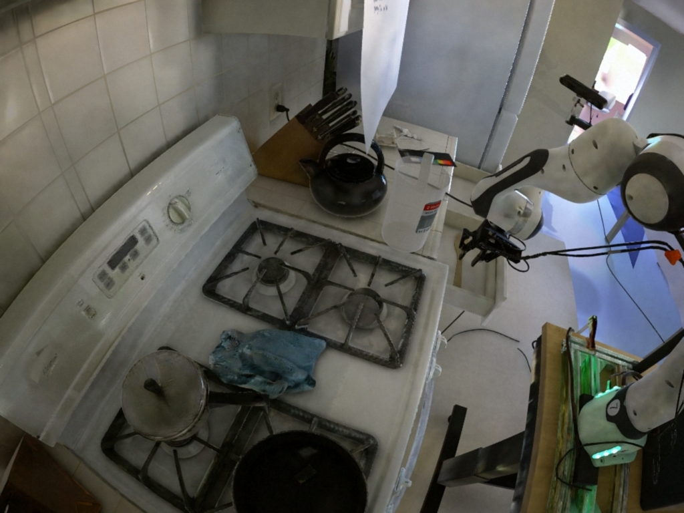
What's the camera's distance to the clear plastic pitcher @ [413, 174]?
The clear plastic pitcher @ [413, 174] sits about 766 mm away.
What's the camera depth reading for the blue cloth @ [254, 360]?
About 539 mm.
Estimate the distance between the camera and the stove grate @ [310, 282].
Its depth is about 716 mm.
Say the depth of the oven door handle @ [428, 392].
It's roughly 724 mm from the lens.
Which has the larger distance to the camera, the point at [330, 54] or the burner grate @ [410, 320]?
The point at [330, 54] is deeper.
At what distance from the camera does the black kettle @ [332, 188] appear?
Somewhere near 806 mm.
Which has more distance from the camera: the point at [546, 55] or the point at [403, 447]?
The point at [546, 55] is more distant.
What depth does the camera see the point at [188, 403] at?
It's about 428 mm away.
